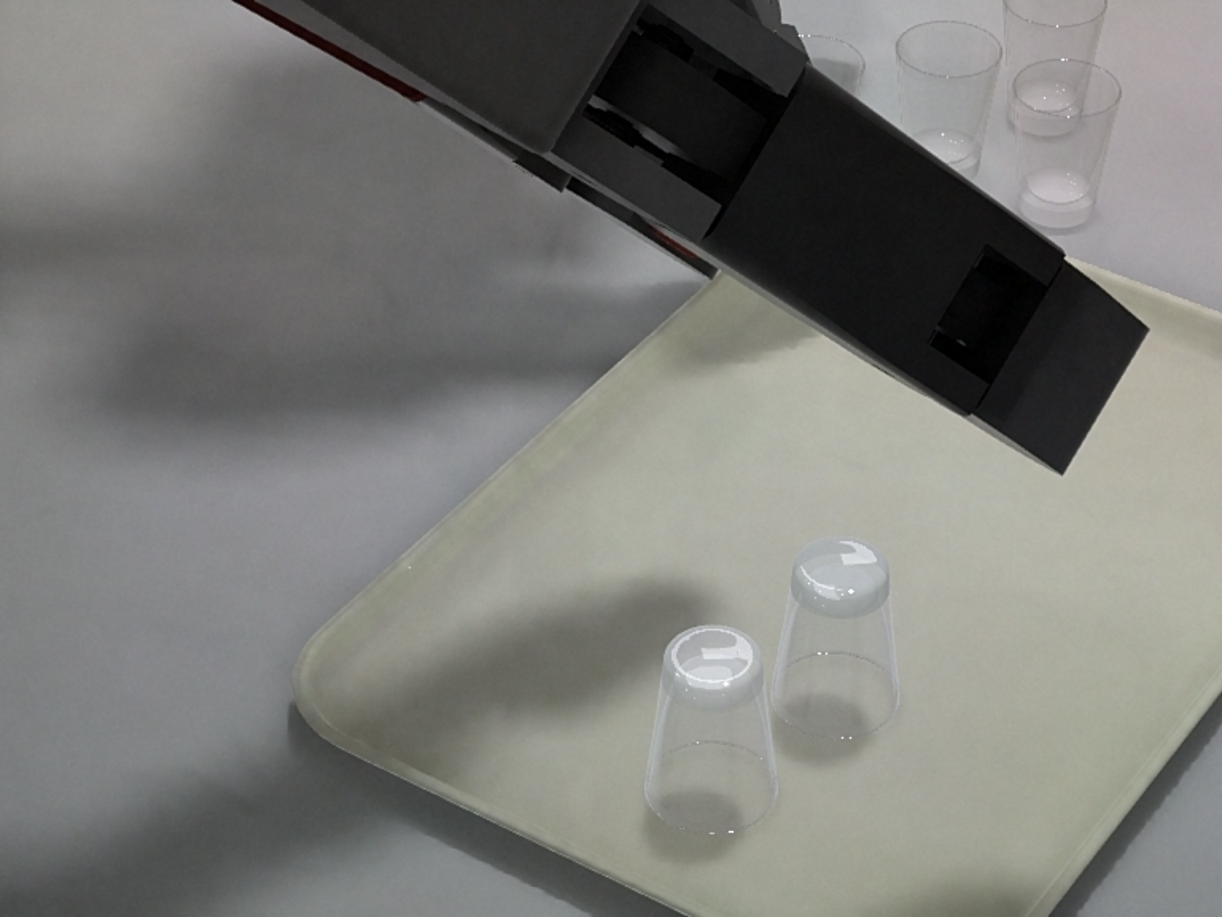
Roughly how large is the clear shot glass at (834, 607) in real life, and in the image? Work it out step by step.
Actual size ≈ 5.2 cm
Endpoints: (834, 536), (834, 740)
Apparent size = 740 − 536 = 204 px
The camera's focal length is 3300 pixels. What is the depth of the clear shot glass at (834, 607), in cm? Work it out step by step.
Distance = focal length × actual size / apparent size = 3300 × 5.2 / 204 = 84.1 cm
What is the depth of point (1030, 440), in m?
0.709
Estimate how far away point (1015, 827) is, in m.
0.815
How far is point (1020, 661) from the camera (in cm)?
86.2
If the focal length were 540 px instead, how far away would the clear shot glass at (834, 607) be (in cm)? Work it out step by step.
Distance = focal length × actual size / apparent size = 540 × 5.2 / 204 = 13.8 cm
